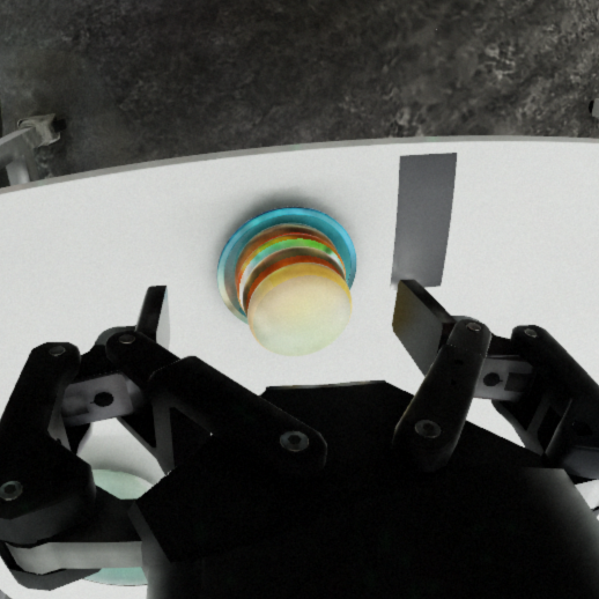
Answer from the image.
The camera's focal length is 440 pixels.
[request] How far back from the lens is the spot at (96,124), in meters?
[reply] 0.898 m.
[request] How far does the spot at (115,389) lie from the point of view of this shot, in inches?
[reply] 4.2 in.
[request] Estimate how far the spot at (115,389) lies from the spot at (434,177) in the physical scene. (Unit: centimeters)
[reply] 26.3 cm.
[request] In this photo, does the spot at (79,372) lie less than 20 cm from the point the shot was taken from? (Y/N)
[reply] Y.
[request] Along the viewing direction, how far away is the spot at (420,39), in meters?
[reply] 0.958 m.
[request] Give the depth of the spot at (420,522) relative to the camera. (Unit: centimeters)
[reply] 4.1 cm.
